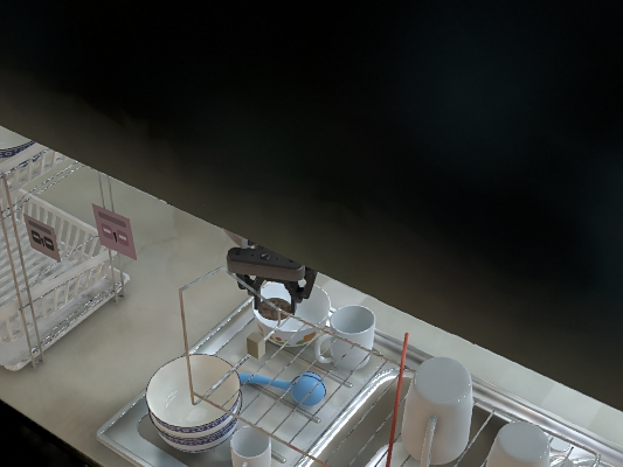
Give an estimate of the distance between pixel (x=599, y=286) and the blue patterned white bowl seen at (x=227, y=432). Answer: 87.7 cm
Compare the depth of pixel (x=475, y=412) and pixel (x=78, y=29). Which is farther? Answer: pixel (x=475, y=412)
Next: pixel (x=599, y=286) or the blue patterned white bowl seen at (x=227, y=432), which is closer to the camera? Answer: pixel (x=599, y=286)
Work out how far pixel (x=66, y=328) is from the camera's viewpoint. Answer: 175.7 cm
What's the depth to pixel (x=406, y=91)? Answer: 80.2 cm
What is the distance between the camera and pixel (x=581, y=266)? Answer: 78.9 cm
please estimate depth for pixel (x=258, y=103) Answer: 91.2 cm
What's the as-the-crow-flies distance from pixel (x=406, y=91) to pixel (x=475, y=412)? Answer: 97.6 cm
